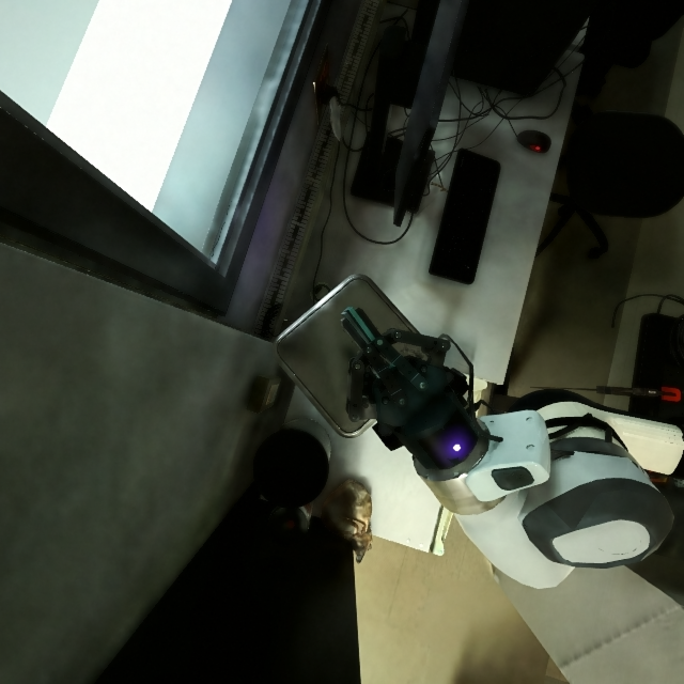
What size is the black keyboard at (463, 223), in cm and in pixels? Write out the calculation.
Real size ≈ 44.4 cm
Edges: (450, 279), (480, 155)
Size in the image = sqrt((480 - 450)^2 + (279 - 155)^2) = 128 px
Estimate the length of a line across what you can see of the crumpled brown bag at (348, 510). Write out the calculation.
Real size ≈ 15.0 cm
Edges: (332, 492), (371, 536)
Size in the image = sqrt((371 - 332)^2 + (536 - 492)^2) = 59 px
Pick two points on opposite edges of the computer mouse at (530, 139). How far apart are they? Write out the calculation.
Real size ≈ 11.3 cm
Edges: (517, 135), (550, 146)
Size in the image = sqrt((550 - 517)^2 + (146 - 135)^2) = 35 px
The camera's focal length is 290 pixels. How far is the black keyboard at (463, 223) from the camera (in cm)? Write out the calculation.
Distance = focal length * real size / size in the image = 290 * 44.4 / 128 = 100.6 cm
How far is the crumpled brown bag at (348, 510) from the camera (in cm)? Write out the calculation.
Distance = focal length * real size / size in the image = 290 * 15.0 / 59 = 73.7 cm
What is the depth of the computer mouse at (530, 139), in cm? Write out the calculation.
Distance = focal length * real size / size in the image = 290 * 11.3 / 35 = 93.6 cm
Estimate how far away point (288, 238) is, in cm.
82.8
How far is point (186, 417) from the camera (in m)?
0.370
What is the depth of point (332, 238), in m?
0.980
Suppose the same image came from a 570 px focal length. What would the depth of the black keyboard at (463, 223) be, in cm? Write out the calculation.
Distance = focal length * real size / size in the image = 570 * 44.4 / 128 = 197.7 cm
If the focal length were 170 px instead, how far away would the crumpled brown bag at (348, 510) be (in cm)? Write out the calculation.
Distance = focal length * real size / size in the image = 170 * 15.0 / 59 = 43.2 cm
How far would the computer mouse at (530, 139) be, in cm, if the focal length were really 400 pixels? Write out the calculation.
Distance = focal length * real size / size in the image = 400 * 11.3 / 35 = 129.1 cm
